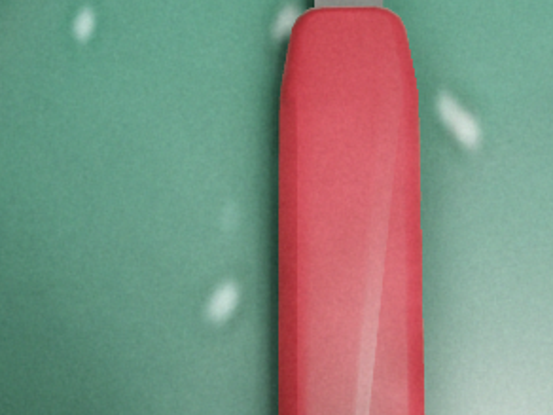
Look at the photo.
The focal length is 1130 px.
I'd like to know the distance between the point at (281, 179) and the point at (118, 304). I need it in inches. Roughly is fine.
1 in.
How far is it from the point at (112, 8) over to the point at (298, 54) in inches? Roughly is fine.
1 in.
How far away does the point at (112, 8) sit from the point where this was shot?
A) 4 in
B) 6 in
B) 6 in
